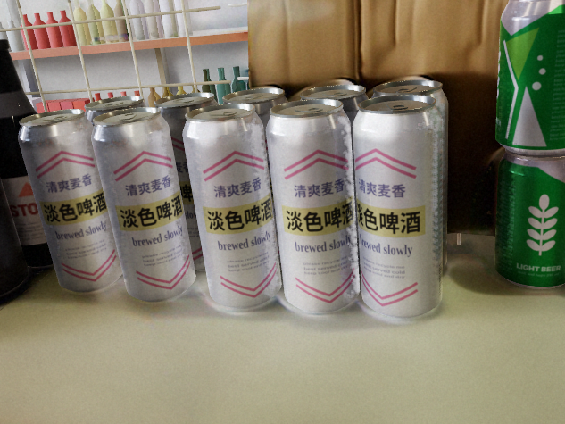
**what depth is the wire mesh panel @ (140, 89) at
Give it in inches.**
22.0

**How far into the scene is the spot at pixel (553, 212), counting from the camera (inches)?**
16.2

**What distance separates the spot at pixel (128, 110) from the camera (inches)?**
18.7

